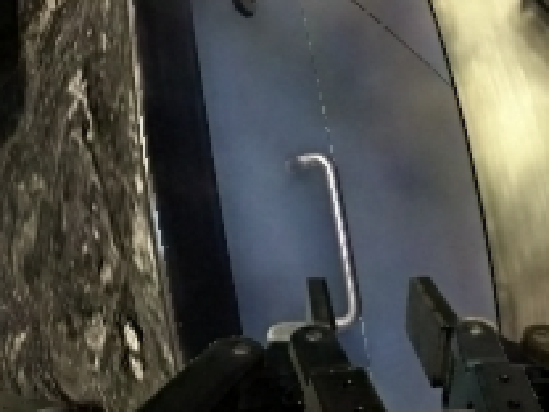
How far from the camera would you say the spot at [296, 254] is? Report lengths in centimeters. 29.8 centimeters
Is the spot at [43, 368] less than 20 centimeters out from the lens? No
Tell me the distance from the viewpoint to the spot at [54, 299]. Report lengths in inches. 9.3 inches
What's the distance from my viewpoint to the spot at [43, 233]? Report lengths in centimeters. 24.1 centimeters
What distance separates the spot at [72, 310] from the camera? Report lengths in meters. 0.227 meters
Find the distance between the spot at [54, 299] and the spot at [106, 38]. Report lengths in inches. 5.3 inches
